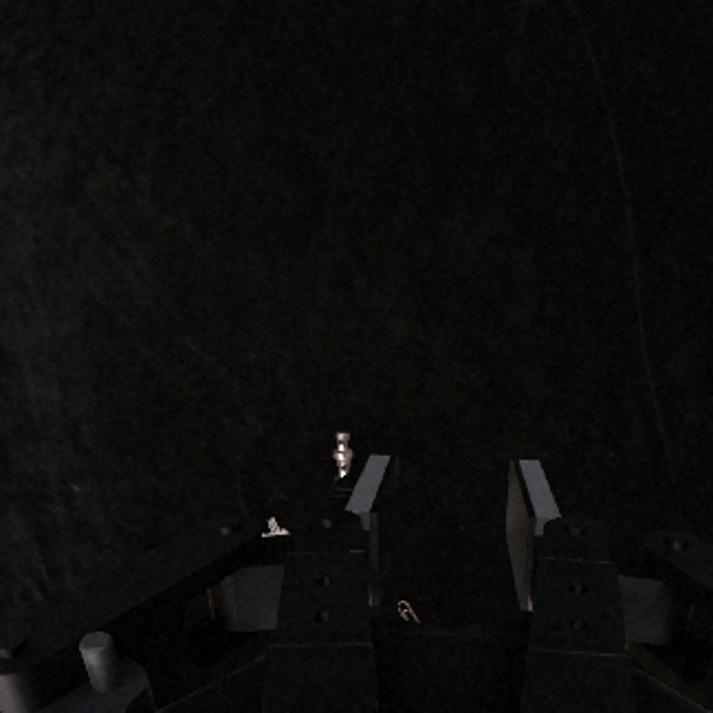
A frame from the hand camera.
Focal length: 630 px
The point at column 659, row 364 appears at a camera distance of 0.341 m.
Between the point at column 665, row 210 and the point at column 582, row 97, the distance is 0.081 m.
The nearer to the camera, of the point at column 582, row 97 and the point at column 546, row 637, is the point at column 546, row 637.
